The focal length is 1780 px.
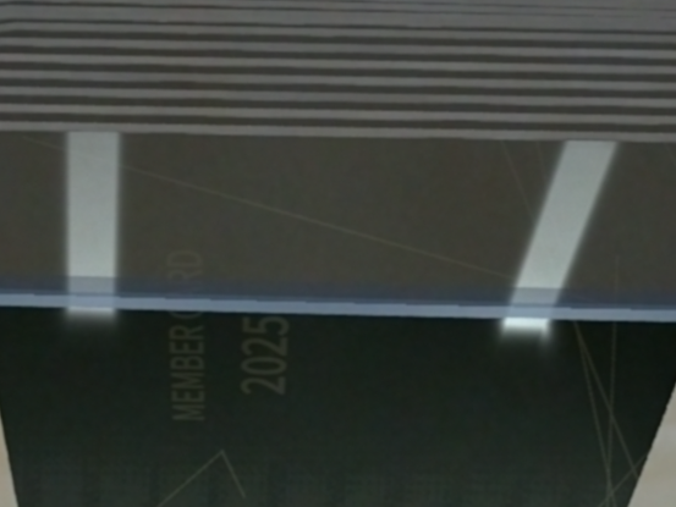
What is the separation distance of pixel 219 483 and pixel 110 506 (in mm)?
10

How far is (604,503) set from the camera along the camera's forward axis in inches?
6.19

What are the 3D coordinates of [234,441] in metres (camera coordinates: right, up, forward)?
(-0.009, -0.016, 0.147)

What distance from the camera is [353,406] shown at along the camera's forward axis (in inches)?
5.64

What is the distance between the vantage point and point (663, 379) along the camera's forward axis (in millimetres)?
141

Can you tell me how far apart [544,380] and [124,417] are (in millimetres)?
34

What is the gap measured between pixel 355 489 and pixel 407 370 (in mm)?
19

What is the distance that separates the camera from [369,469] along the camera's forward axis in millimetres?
152

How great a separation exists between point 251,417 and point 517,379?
0.071ft

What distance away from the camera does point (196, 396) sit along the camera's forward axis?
14.2cm

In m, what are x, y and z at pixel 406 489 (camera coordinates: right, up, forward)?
(0.006, -0.020, 0.154)

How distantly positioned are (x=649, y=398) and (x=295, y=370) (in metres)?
0.029

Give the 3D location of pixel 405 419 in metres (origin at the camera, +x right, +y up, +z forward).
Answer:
(0.005, -0.014, 0.145)

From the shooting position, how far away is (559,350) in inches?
5.40

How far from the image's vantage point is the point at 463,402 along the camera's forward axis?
0.143 m

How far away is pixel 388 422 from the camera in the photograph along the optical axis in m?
0.145

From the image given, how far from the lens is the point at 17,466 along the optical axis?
150mm
